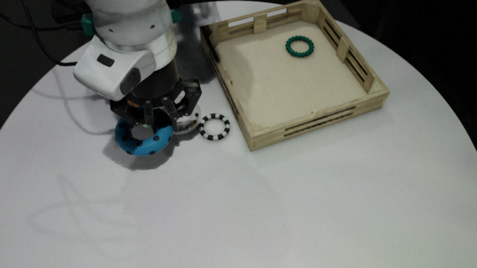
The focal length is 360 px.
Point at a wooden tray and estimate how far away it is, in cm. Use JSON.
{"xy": [285, 95], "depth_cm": 73.1}
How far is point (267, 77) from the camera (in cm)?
75.7
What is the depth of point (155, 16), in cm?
38.9
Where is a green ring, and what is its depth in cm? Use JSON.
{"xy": [289, 50], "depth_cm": 78.7}
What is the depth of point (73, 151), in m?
0.667
